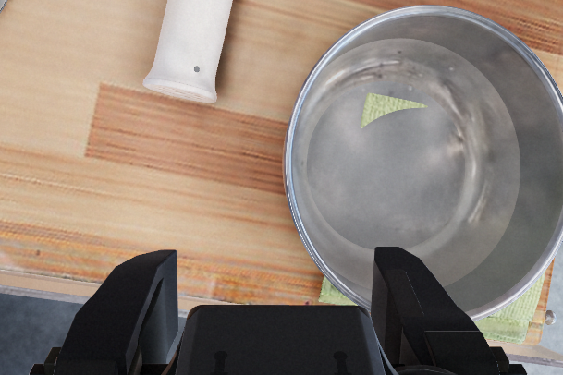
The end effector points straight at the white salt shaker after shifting 0.029 m to the left and 0.056 m up.
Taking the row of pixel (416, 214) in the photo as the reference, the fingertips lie below it.
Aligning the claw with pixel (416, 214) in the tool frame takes 0.065 m to the right and 0.033 m down.
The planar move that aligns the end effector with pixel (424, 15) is 0.058 m to the right and 0.058 m up.
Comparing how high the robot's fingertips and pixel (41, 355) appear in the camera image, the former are higher.
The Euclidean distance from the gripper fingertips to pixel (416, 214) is 0.141 m.
